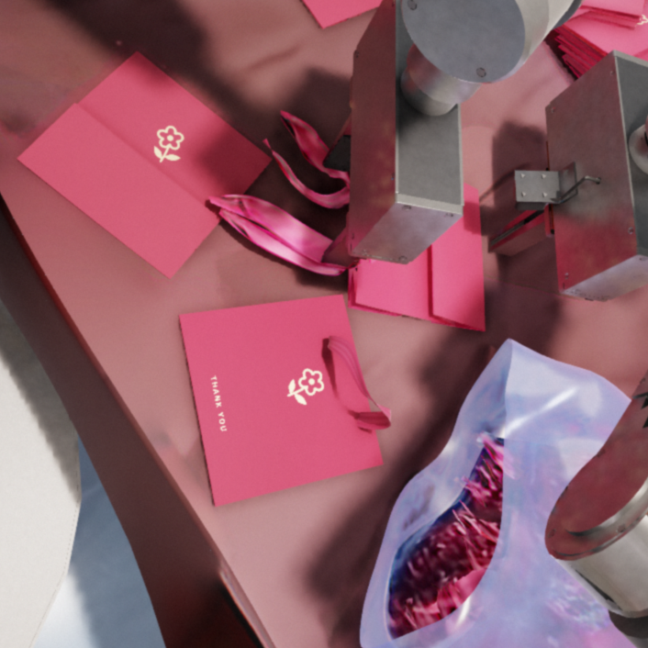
Estimate depth: the paper gift bag seen at <277, 432>. (Unit: millimetres)
560
teleop here, will the flat pink bag seen at <126, 152> fit between the pads at 90 mm open?
No
What distance is the flat pink bag seen at <126, 152> from the camera at, in millimetres?
585
